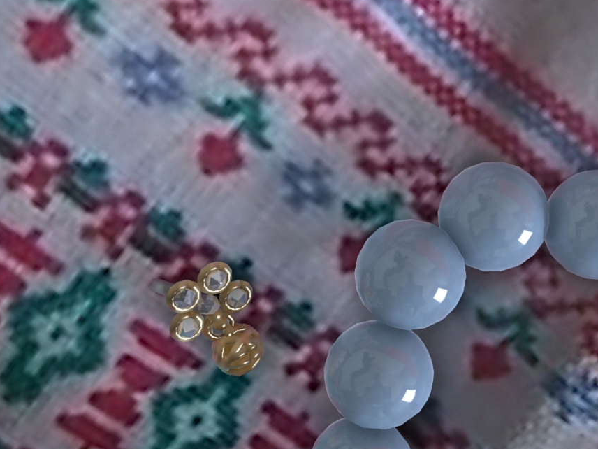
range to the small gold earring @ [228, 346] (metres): 0.110
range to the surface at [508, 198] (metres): 0.102
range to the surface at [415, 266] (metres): 0.101
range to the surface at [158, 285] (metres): 0.109
